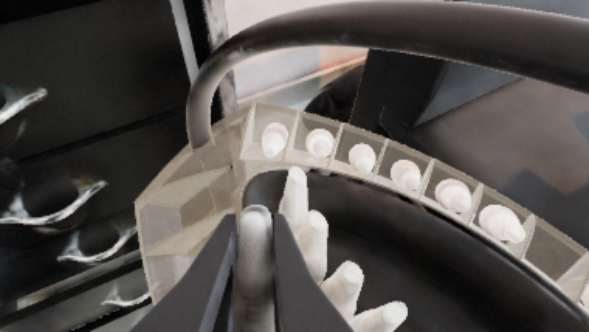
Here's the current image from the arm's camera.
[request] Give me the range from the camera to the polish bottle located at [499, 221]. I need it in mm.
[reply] Roughly 252 mm.
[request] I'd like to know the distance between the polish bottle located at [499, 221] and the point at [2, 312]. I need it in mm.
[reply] Roughly 685 mm.
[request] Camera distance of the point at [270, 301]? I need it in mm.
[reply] Roughly 111 mm.
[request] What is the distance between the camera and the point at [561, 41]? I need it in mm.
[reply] Roughly 81 mm.
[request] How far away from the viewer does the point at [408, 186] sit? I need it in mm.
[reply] Roughly 249 mm.
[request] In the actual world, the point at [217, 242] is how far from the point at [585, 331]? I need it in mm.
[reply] Roughly 246 mm.
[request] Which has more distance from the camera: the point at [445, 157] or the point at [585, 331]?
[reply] The point at [445, 157].
